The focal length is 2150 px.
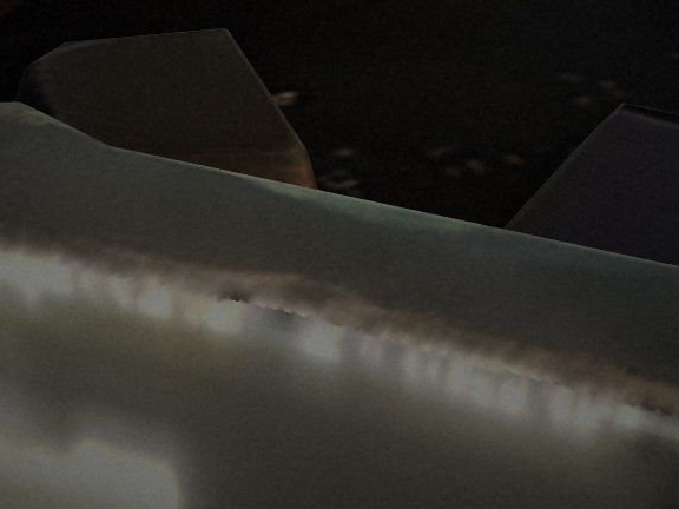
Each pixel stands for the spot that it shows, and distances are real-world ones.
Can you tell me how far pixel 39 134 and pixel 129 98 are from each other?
0.043 metres

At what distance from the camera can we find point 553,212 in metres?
0.359

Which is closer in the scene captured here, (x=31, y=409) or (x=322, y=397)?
(x=322, y=397)

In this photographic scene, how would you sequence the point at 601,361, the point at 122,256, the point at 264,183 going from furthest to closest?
the point at 264,183, the point at 122,256, the point at 601,361

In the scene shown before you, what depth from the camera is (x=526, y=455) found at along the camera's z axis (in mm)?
258

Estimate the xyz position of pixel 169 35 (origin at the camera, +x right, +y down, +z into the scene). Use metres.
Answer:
(-0.029, -0.037, 0.368)

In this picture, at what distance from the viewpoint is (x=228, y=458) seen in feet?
0.921

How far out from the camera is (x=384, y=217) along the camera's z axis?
28.6 centimetres

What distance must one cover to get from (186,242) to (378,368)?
3.3 cm

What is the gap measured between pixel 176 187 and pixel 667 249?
95 millimetres

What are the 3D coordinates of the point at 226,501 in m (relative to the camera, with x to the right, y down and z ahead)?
(-0.015, 0.033, 0.285)

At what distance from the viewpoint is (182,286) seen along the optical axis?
271mm

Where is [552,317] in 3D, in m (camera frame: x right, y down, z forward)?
(0.026, 0.008, 0.262)

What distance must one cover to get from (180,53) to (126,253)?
0.307 feet

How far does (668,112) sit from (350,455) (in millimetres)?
140

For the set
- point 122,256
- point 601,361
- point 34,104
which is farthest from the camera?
point 34,104

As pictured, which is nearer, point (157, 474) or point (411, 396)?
point (411, 396)

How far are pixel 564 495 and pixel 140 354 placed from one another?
0.058 metres

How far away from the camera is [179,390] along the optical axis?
27.8cm

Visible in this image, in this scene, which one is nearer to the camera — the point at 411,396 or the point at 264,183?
the point at 411,396

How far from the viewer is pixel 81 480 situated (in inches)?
11.54

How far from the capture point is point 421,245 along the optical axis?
279mm

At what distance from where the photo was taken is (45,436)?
29.2 centimetres
